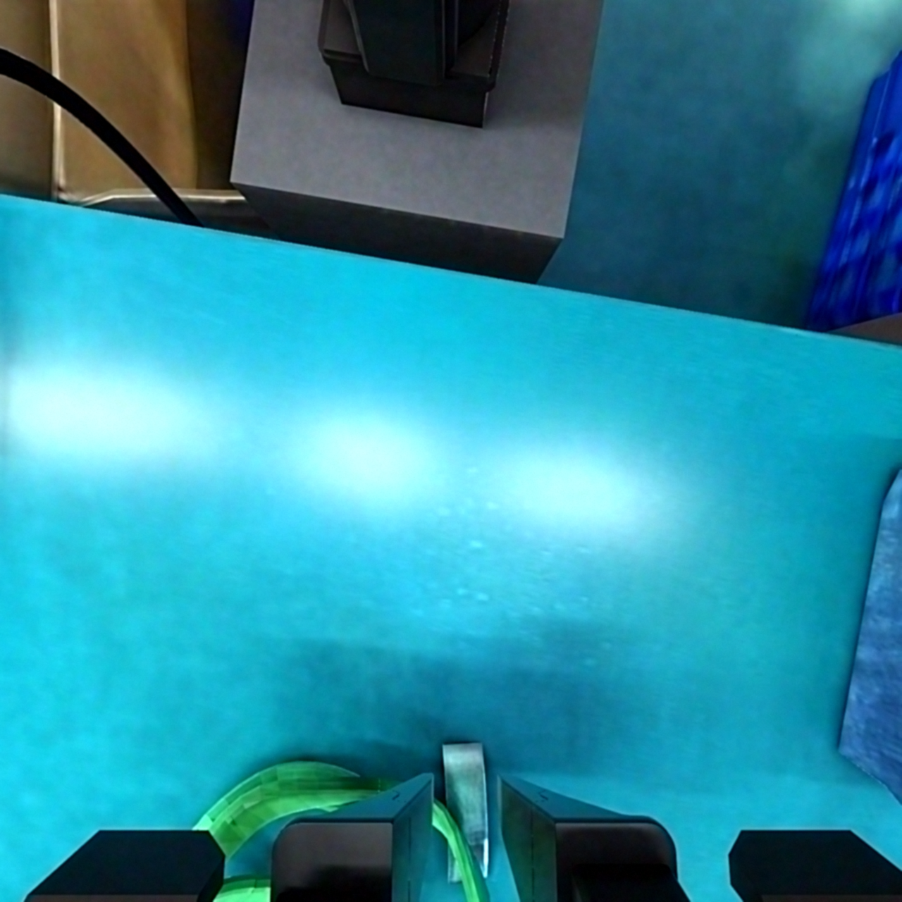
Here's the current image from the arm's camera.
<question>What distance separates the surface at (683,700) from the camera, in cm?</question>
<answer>19.7</answer>
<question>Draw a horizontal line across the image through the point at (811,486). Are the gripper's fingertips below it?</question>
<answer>yes</answer>
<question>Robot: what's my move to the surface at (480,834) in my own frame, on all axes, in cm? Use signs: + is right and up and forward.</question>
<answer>(0.7, -3.2, 2.2)</answer>
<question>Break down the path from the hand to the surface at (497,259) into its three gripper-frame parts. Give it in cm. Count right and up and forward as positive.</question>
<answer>(1.7, 22.7, 1.7)</answer>
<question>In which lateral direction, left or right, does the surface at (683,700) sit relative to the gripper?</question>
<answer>right</answer>
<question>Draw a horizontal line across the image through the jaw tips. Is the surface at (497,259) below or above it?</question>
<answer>above</answer>
